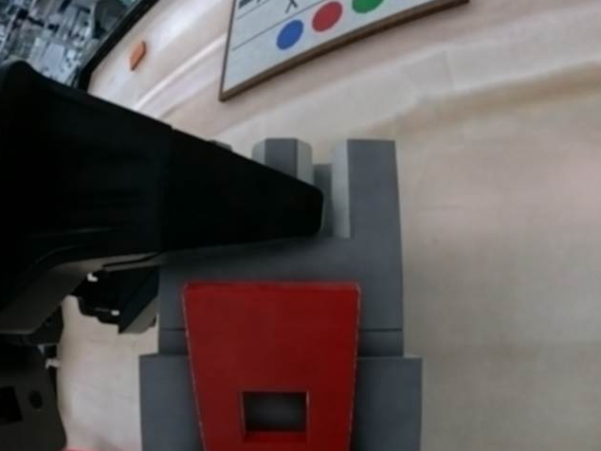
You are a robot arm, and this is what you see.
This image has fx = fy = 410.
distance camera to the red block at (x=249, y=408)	8 centimetres
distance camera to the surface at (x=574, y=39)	13 centimetres
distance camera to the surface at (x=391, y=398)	8 centimetres
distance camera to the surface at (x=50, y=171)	8 centimetres
